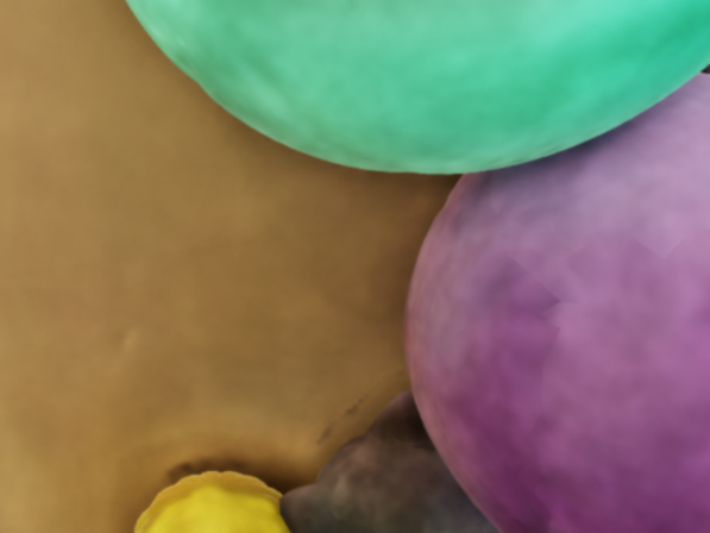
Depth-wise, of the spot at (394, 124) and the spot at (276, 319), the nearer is the spot at (394, 124).
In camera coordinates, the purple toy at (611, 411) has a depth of 6.4 cm.
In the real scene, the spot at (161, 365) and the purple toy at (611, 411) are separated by 7.1 cm, point to point.
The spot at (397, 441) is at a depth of 10.5 cm.
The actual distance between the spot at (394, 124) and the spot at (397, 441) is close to 6.5 cm.
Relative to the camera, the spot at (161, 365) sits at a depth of 10.6 cm.
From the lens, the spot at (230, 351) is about 11.0 cm away.
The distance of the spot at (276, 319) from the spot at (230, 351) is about 1.0 cm.
